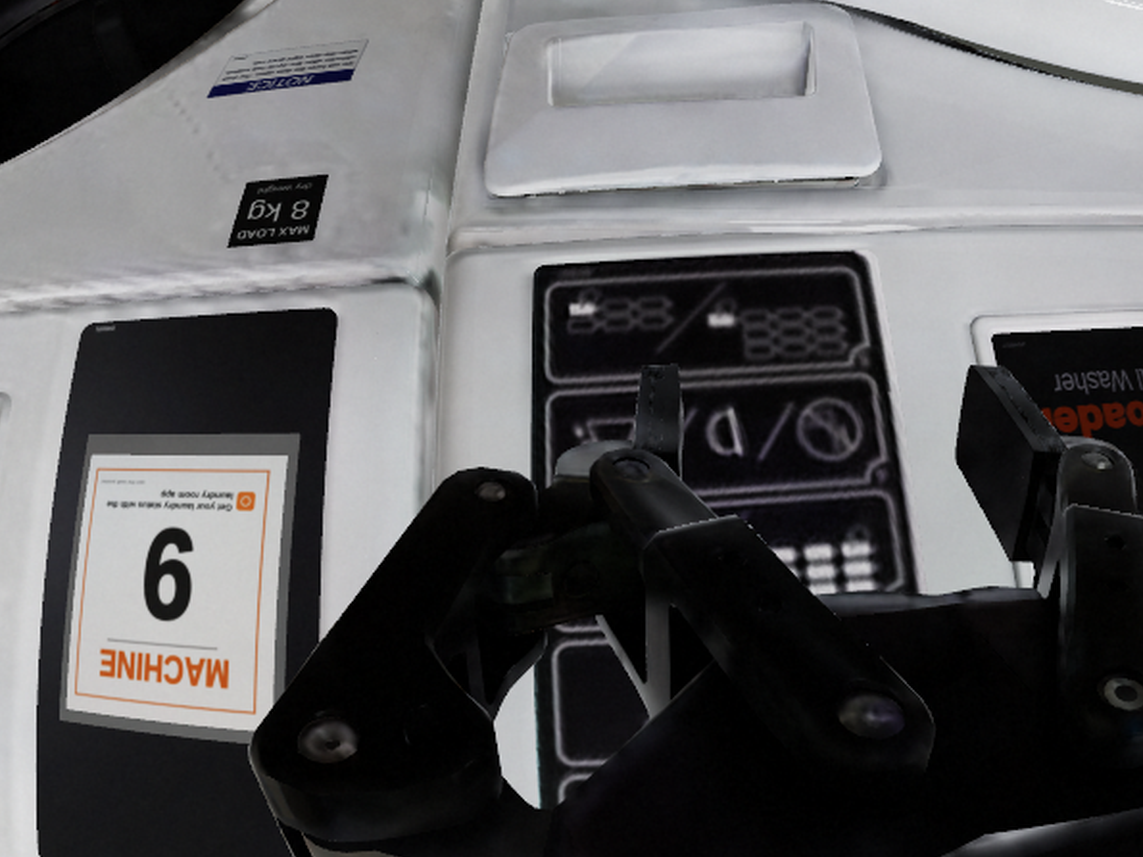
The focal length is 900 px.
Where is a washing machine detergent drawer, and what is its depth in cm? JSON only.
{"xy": [707, 91], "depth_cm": 34.6}
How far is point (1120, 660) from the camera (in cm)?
7.8
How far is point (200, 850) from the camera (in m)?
0.218
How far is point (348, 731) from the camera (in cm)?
7.5
